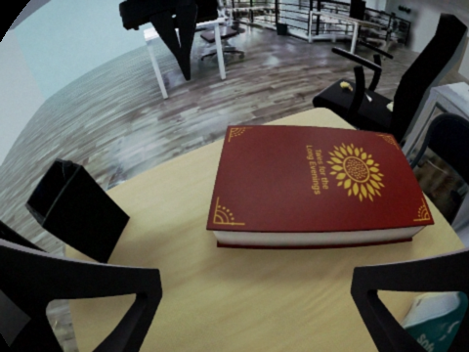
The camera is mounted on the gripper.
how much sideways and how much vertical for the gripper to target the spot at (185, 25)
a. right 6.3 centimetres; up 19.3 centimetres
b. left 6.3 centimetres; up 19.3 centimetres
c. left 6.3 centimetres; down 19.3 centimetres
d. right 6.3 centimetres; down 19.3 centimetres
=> b. left 6.3 centimetres; up 19.3 centimetres
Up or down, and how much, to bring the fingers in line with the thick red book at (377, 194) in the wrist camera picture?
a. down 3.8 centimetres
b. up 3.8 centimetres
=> b. up 3.8 centimetres
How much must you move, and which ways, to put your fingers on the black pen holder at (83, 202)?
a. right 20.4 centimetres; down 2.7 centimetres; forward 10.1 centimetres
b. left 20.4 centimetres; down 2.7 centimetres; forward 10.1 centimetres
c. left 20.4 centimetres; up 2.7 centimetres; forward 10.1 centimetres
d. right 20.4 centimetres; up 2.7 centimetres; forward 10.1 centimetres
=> c. left 20.4 centimetres; up 2.7 centimetres; forward 10.1 centimetres
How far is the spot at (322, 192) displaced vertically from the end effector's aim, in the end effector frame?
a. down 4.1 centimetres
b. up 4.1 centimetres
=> b. up 4.1 centimetres
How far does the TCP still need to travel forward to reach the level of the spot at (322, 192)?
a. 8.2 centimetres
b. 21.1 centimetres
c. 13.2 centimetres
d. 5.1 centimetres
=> c. 13.2 centimetres
